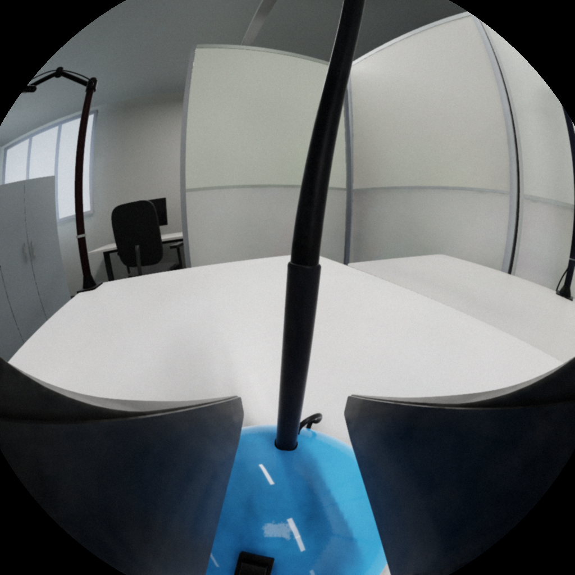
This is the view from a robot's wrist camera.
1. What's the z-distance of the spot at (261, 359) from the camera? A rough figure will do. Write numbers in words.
Twenty-five centimetres.
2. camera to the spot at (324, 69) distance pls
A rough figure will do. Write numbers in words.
One hundred centimetres.
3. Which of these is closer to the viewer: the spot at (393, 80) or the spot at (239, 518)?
The spot at (239, 518).
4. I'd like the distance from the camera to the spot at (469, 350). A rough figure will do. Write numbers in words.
Twenty-two centimetres.
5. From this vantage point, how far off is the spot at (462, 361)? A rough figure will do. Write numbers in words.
Twenty-one centimetres.
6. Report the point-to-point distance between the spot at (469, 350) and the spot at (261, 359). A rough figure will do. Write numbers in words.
Twenty-seven centimetres.
